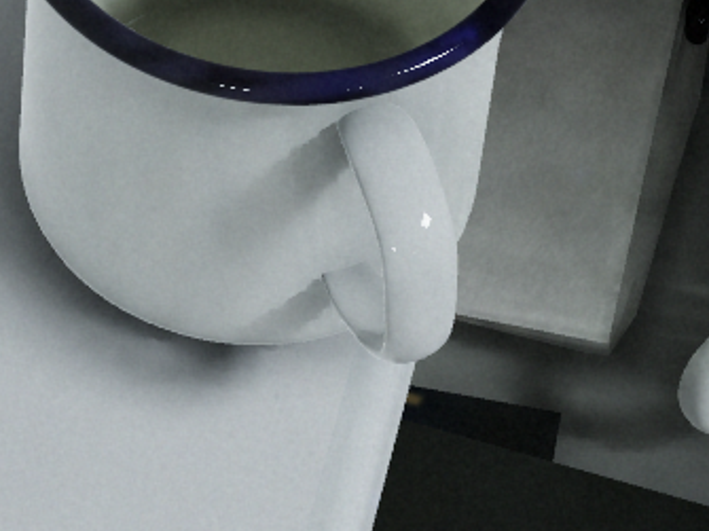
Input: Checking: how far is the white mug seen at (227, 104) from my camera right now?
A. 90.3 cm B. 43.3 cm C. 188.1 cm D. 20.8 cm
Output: A
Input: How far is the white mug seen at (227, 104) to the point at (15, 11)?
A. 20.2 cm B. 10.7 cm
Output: B
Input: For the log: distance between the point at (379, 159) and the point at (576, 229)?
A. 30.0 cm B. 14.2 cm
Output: A
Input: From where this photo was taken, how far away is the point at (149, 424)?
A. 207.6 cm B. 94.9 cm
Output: B
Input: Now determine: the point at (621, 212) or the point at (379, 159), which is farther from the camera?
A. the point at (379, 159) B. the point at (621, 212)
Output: B
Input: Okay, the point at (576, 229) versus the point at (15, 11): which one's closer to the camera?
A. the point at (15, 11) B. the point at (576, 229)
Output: A
